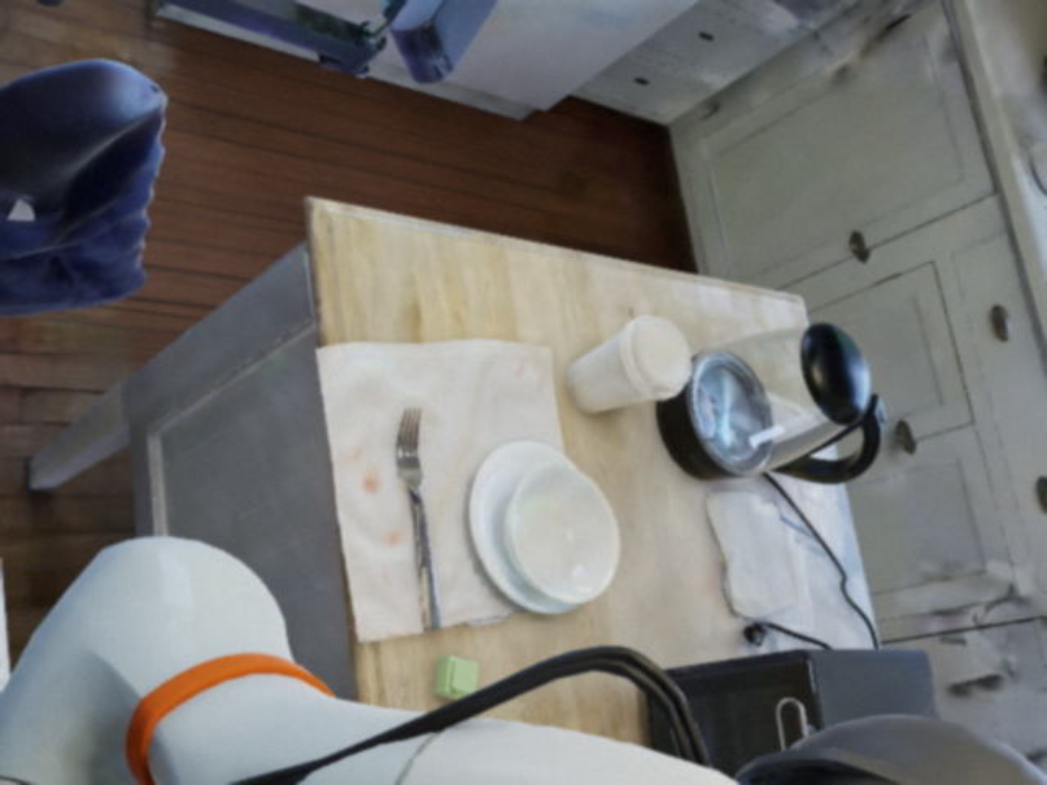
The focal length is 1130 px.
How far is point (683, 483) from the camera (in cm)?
130.4
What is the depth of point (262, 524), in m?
1.183
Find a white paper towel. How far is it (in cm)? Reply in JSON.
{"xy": [748, 551], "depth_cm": 132.0}
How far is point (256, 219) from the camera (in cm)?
213.0
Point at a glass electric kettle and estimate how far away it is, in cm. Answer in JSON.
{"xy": [789, 403], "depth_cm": 118.5}
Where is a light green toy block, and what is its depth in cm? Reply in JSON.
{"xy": [458, 679], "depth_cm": 99.1}
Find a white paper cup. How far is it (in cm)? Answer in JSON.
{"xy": [599, 372], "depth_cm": 117.9}
